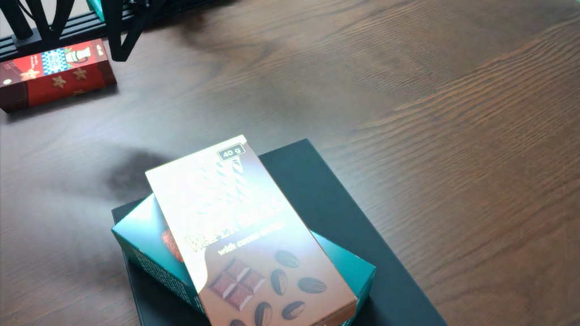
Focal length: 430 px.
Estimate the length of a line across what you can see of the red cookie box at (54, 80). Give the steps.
True size ~ 7.1 cm
Opposite edges: (46, 51), (59, 99)
Apparent size = sqrt((59 - 46)**2 + (99 - 51)**2) = 50 px
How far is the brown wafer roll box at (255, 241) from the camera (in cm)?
25.3
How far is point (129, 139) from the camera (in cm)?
52.3
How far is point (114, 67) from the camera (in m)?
0.626
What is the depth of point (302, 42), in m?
0.660
